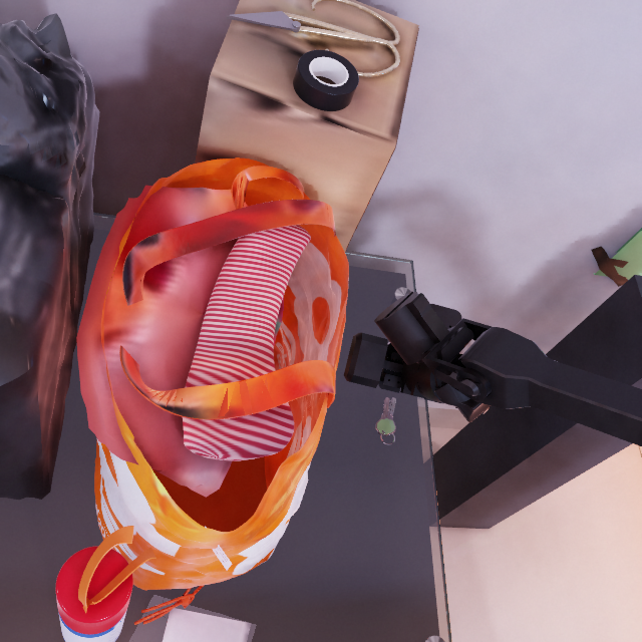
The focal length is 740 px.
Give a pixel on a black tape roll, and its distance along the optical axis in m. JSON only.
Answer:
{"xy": [325, 59], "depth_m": 0.645}

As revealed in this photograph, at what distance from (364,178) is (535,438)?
0.709m

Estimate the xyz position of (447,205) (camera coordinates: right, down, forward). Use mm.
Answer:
(181, -165, 1049)

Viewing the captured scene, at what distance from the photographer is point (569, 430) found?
1138 mm

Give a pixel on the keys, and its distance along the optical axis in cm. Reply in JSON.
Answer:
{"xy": [387, 429], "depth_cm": 97.6}

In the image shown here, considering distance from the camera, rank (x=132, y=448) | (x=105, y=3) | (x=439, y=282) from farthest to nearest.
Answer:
(x=439, y=282) > (x=105, y=3) > (x=132, y=448)

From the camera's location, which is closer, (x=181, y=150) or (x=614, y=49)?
(x=614, y=49)

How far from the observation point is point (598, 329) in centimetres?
108.7

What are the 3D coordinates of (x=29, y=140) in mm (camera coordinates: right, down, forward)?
(-231, -143, 583)

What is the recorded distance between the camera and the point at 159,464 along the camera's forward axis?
1.796ft

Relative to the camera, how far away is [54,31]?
0.676 meters

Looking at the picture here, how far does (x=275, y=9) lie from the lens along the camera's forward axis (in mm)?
691

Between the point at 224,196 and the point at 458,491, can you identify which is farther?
the point at 458,491

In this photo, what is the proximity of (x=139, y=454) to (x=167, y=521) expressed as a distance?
0.057 m

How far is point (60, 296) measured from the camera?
0.631 meters

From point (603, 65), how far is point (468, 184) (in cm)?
23.1

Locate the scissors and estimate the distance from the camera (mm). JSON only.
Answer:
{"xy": [261, 17], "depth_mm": 668}

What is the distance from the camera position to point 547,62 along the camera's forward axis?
0.838m

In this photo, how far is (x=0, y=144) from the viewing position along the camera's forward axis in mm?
567

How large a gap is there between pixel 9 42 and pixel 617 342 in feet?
2.772
